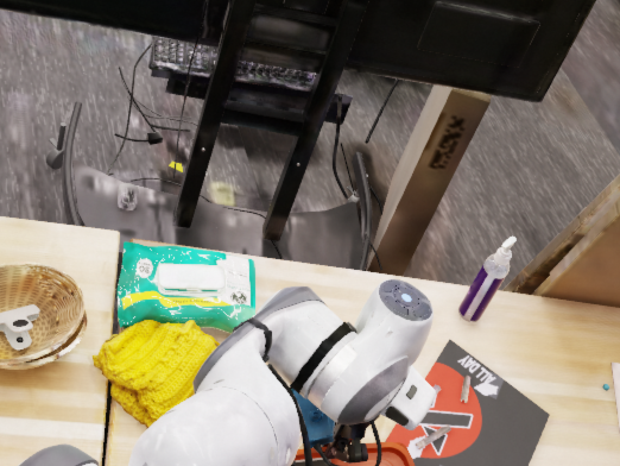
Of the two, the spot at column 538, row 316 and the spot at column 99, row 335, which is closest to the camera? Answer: Between the spot at column 538, row 316 and the spot at column 99, row 335, the one that comes first in depth is the spot at column 99, row 335.
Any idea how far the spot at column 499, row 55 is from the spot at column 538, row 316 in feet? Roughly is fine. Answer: As the crow flies, the spot at column 499, row 55 to the spot at column 538, row 316 is 3 feet.
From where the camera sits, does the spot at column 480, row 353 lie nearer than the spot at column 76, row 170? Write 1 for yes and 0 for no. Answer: 1
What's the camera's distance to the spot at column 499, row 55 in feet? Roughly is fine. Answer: In camera coordinates, the spot at column 499, row 55 has a depth of 8 feet.
